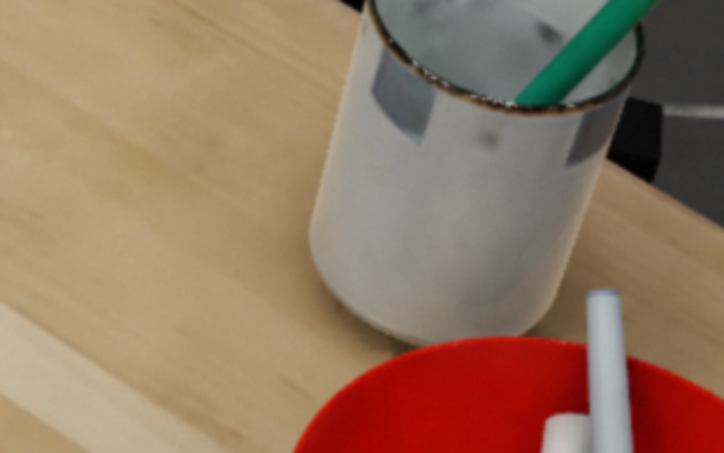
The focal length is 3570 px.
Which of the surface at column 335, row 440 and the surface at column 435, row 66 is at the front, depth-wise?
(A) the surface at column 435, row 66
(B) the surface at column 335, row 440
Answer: (B) the surface at column 335, row 440
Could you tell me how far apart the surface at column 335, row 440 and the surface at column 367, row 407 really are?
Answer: 0.5 in
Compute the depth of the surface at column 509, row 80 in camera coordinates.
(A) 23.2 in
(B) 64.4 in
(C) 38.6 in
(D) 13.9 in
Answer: (C) 38.6 in
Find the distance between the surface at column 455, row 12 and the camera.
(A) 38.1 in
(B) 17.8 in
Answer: (A) 38.1 in
